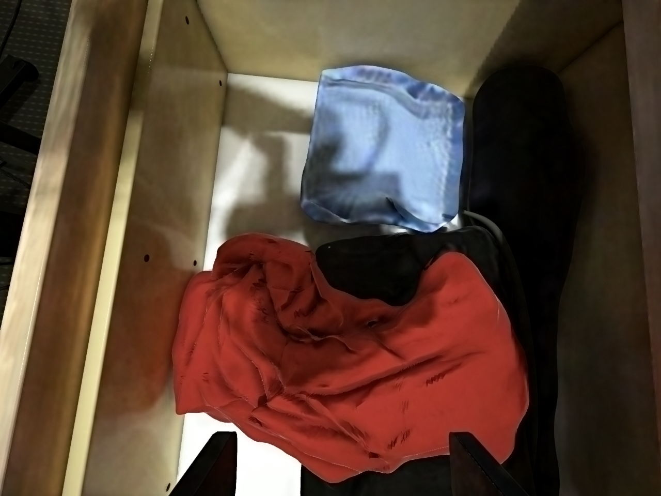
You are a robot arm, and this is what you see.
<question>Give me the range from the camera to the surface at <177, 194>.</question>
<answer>25.0 cm.</answer>
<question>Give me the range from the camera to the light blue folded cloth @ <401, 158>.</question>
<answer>30.2 cm.</answer>
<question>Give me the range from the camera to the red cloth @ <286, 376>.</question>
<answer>19.8 cm.</answer>
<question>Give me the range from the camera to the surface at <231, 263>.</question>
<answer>27.5 cm.</answer>
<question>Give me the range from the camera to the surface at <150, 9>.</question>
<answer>20.6 cm.</answer>
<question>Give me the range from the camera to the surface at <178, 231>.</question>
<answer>25.7 cm.</answer>
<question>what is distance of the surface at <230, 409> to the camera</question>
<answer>23.0 cm.</answer>
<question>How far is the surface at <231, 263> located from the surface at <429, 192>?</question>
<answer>26.0 cm.</answer>
